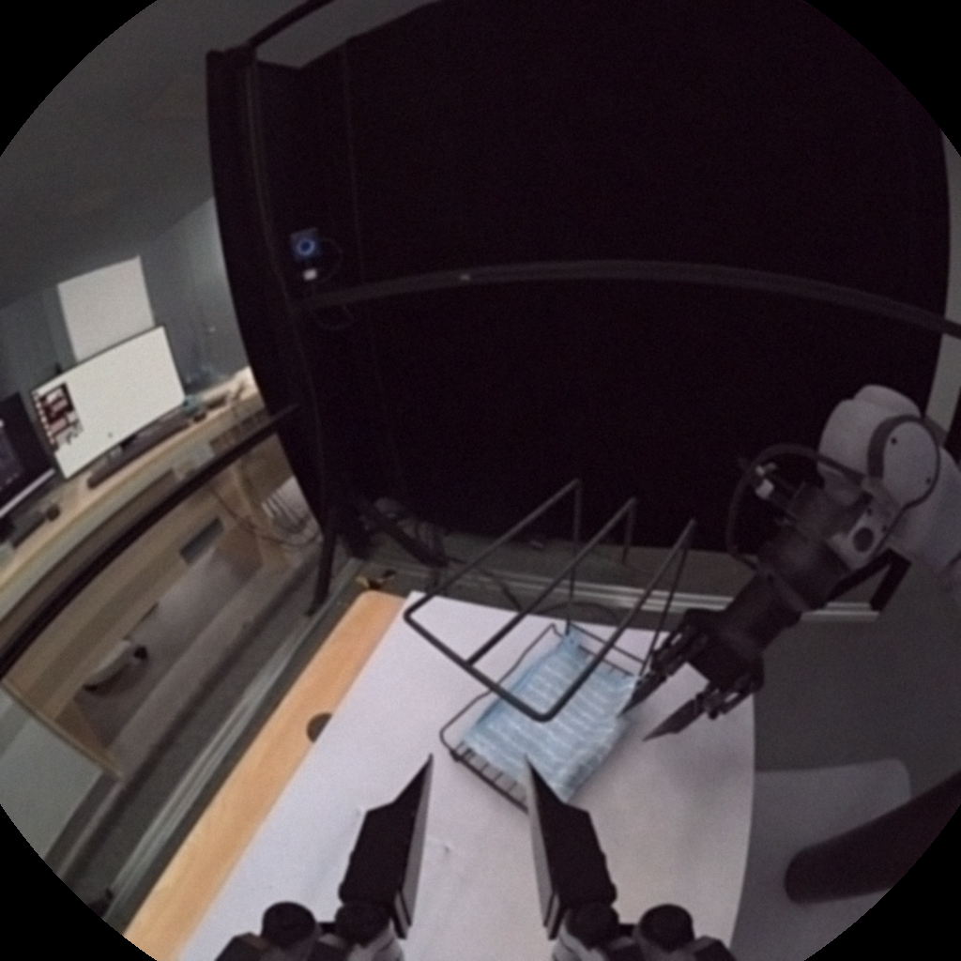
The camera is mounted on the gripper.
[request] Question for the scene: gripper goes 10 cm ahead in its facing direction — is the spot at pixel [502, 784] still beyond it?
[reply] Yep
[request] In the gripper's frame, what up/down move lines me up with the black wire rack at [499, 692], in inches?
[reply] The TCP, moving up or down in gripper coordinates to center on the black wire rack at [499, 692], needs to go 0.7 in down.
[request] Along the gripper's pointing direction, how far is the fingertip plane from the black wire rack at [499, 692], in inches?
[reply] The black wire rack at [499, 692] is 2.9 in ahead.
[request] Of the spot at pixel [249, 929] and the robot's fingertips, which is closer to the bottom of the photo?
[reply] The spot at pixel [249, 929] is closer to the bottom edge than the robot's fingertips.
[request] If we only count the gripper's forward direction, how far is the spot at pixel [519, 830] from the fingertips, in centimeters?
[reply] Something like 18.1 cm.
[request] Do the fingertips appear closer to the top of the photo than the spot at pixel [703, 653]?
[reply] Nope.
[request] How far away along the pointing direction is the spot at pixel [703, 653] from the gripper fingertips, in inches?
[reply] Roughly 6.0 in ahead of the tips.
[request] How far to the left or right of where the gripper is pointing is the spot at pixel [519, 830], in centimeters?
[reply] My estimate is 3.9 cm to the right.
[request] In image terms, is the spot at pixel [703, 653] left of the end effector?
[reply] Nope
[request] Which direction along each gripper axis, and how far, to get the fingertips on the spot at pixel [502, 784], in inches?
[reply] In the end effector's own frame, reaching the spot at pixel [502, 784] takes a move of 0.9 in to the right, 9.2 in down and 9.0 in forward.
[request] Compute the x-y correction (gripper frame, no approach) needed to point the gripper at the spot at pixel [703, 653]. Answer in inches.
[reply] The sideways and vertical offset from the gripper's axis to the spot at pixel [703, 653] is 6.8 in to the right and 1.9 in down.
